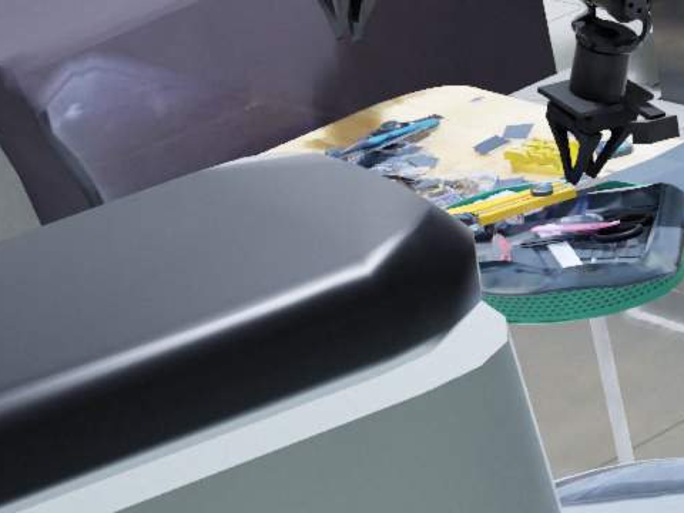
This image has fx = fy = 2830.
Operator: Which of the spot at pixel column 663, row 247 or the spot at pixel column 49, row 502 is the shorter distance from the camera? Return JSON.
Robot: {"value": "spot at pixel column 49, row 502"}
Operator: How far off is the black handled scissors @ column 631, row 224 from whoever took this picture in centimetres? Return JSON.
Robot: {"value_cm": 286}
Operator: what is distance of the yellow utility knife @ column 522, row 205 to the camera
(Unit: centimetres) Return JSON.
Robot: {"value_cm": 297}
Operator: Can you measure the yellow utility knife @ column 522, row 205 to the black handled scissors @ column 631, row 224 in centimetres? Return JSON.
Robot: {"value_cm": 15}
